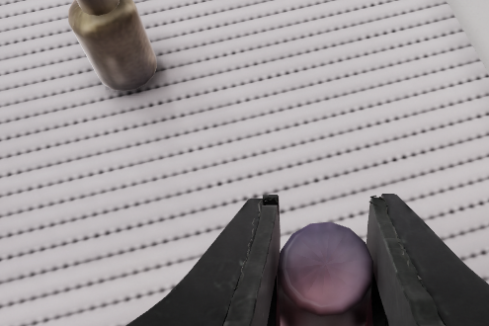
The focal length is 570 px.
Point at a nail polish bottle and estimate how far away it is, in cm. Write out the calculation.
Pixel: (110, 36)
Opposite edges: (85, 53), (143, 24)
Span in pixels = √((143 - 85)² + (53 - 24)²) = 65 px
Physical span ≈ 2.7 cm
Distance = focal length · physical span / span in pixels = 570 · 2.7 / 65 = 23.7 cm
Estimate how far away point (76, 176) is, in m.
0.233
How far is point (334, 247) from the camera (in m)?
0.085
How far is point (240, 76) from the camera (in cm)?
25.5
